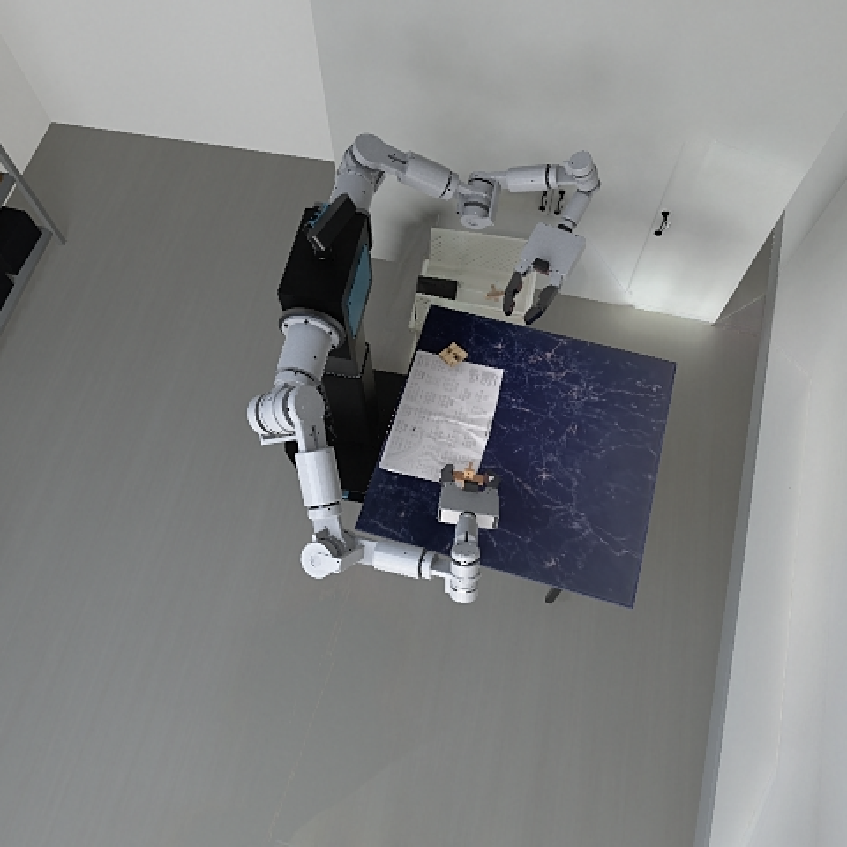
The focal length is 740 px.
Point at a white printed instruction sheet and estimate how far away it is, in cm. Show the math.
Pixel: (449, 433)
Opposite edges: (398, 408), (490, 431)
Span in the image = √((490 − 398)² + (431 − 408)²) = 95 px
True span ≈ 29.0 cm
Distance from the camera = focal length × true span / span in the image = 740 × 29.0 / 95 = 225.9 cm
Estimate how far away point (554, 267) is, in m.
2.104
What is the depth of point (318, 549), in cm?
171.5
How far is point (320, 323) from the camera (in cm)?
185.5
